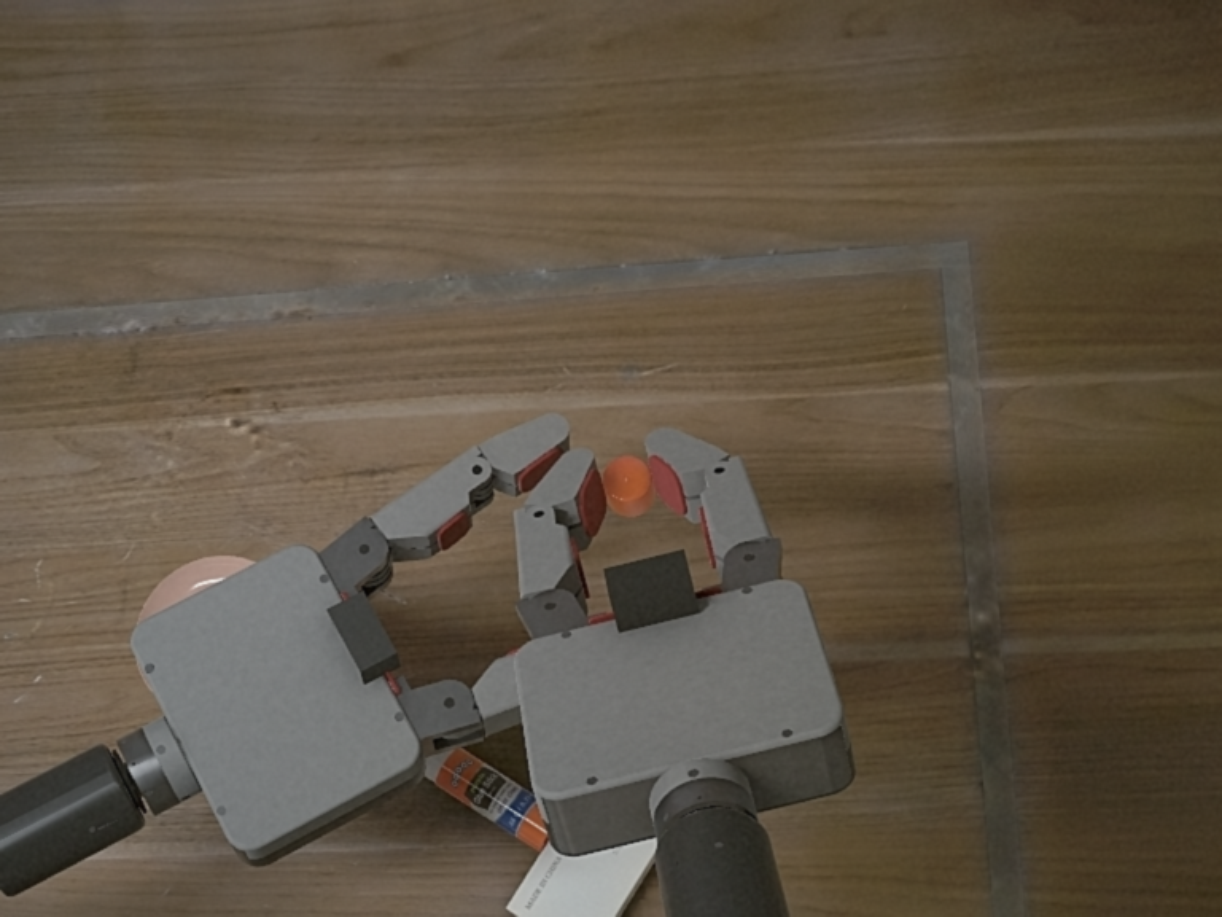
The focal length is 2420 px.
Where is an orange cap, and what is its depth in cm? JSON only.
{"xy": [626, 478], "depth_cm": 130.0}
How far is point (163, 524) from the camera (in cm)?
155.8
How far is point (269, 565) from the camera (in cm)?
132.4
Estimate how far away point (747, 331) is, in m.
1.56
